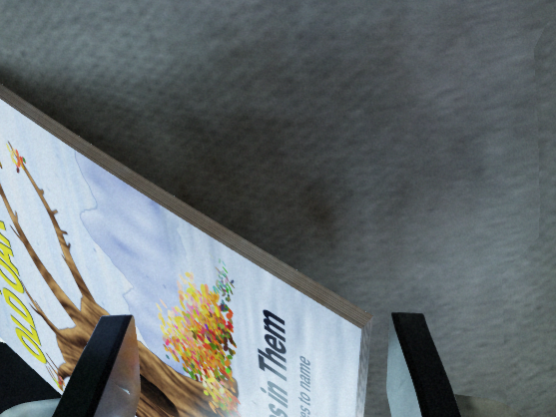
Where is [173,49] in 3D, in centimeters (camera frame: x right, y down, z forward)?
(-2.4, -3.6, 15.3)

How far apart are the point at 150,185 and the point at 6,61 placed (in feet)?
0.214

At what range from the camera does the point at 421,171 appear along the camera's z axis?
158mm

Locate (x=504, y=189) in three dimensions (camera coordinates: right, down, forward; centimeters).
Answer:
(5.5, -0.5, 16.2)

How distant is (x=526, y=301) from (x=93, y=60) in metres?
0.128

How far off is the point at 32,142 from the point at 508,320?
5.38 inches

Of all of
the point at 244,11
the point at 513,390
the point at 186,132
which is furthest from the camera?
the point at 513,390

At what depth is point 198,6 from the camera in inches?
5.73

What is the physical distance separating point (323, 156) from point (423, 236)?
0.034 meters

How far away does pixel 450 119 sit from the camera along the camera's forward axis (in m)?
0.152

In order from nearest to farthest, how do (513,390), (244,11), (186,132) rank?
(244,11), (186,132), (513,390)

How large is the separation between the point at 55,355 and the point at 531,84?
0.202 metres

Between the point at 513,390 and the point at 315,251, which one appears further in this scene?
the point at 513,390

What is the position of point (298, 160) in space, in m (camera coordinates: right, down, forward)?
(0.005, -0.011, 0.160)

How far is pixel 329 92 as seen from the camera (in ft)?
0.489

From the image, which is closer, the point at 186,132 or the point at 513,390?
the point at 186,132

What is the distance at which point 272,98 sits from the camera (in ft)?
0.500

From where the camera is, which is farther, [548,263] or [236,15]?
[548,263]

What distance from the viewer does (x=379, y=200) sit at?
0.535 feet

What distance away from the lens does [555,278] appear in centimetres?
17.9

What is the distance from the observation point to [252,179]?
0.548ft

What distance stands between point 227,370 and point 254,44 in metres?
0.081

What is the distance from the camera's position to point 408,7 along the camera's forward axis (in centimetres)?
13.8
